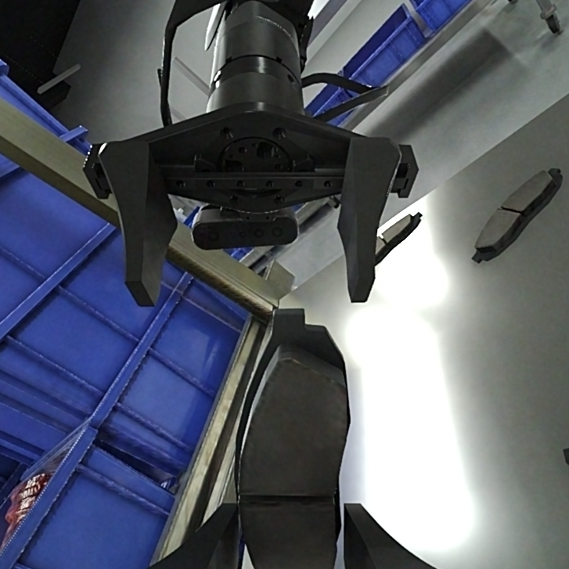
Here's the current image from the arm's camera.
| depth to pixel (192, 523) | 45.6 cm |
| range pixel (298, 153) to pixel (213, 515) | 16.0 cm |
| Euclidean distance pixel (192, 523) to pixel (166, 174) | 43.2 cm |
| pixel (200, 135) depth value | 18.4 cm |
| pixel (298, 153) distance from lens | 19.5 cm |
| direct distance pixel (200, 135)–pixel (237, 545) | 17.2 cm |
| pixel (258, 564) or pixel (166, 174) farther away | Pixel (166, 174) |
